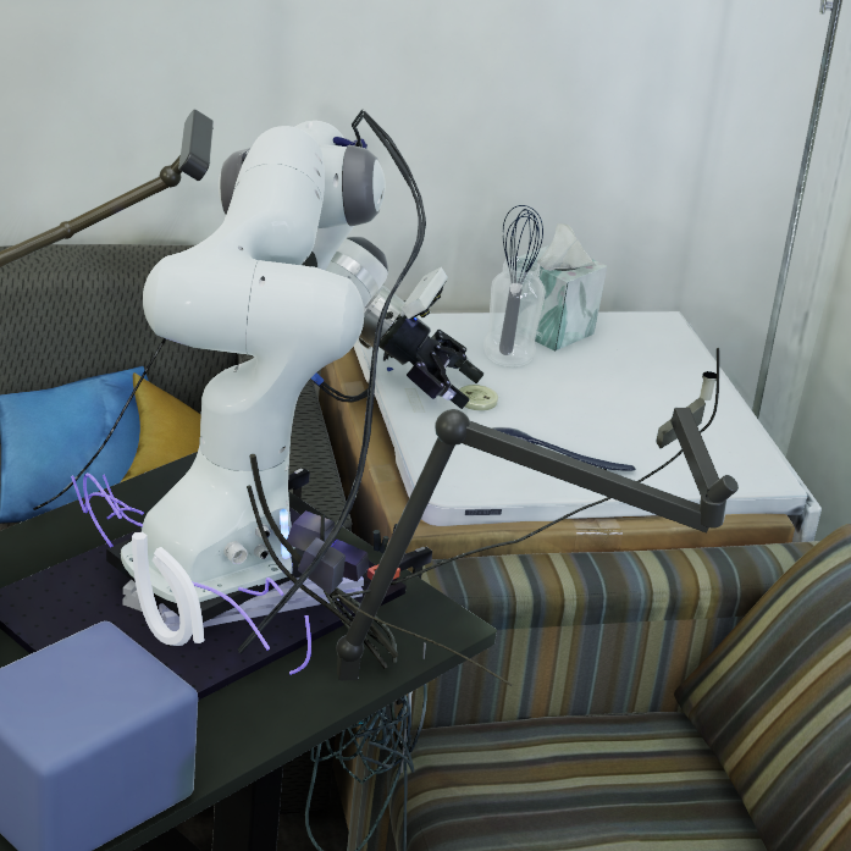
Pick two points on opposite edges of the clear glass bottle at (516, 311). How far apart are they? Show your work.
Physical size ≈ 8.3 cm
Edges: (489, 307), (539, 315)
Size in pixels = √((539 - 489)² + (315 - 307)²) = 51 px
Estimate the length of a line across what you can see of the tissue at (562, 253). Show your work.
Physical size ≈ 7.4 cm
Edges: (542, 267), (579, 242)
Size in pixels = √((579 - 542)² + (267 - 242)²) = 45 px
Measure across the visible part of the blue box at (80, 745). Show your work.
Physical size ≈ 21.2 cm
Edges: (29, 654), (128, 831)
Size in pixels = √((128 - 29)² + (831 - 654)²) = 203 px
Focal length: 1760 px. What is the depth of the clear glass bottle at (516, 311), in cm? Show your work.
Distance from the camera = focal length · physical size / size in pixels = 1760 · 8.3 / 51 = 286.4 cm
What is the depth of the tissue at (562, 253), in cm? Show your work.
Distance from the camera = focal length · physical size / size in pixels = 1760 · 7.4 / 45 = 289.4 cm
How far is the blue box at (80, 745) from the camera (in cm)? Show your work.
Distance from the camera = focal length · physical size / size in pixels = 1760 · 21.2 / 203 = 183.8 cm
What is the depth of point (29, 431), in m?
2.837
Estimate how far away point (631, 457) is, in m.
2.710
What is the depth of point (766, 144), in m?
3.244
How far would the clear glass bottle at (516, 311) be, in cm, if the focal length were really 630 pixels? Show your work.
Distance from the camera = focal length · physical size / size in pixels = 630 · 8.3 / 51 = 102.5 cm
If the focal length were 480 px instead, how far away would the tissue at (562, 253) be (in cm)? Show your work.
Distance from the camera = focal length · physical size / size in pixels = 480 · 7.4 / 45 = 78.9 cm
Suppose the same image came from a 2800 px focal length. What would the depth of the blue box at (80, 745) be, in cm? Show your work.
Distance from the camera = focal length · physical size / size in pixels = 2800 · 21.2 / 203 = 292.4 cm
